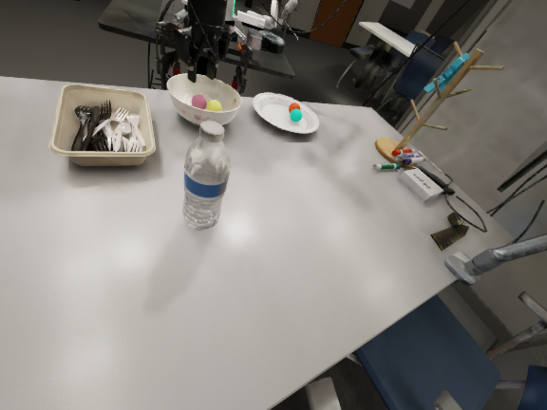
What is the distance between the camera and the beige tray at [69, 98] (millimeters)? 494
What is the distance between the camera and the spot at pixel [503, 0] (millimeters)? 1071
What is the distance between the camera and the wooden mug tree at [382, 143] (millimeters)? 868
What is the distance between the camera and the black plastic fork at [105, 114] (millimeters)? 518
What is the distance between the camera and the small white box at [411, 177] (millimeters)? 733
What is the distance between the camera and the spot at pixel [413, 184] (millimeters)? 730
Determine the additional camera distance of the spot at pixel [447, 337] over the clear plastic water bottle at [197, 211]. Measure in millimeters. 410
